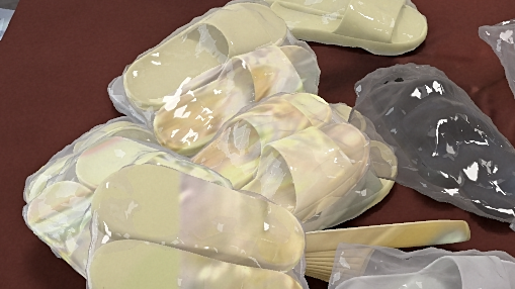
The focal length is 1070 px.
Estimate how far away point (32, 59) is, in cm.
175.0
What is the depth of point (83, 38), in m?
1.77
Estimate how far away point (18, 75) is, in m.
1.72
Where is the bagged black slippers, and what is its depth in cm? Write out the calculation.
Location: (397, 113)
Endpoints: (402, 184), (481, 111)
Apparent size = √((481 − 402)² + (184 − 111)²) = 108 px
True size ≈ 15.1 cm
Distance from the camera = focal length × true size / apparent size = 1070 × 15.1 / 108 = 149.6 cm
